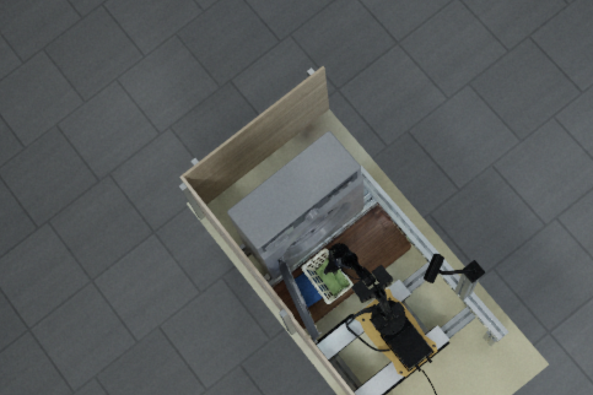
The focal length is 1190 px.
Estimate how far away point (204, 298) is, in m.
4.545
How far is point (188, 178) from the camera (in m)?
3.559
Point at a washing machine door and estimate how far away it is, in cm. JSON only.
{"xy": [303, 313], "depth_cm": 332.5}
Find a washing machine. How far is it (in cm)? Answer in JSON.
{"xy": [310, 185], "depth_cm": 326.5}
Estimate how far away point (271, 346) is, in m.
4.463
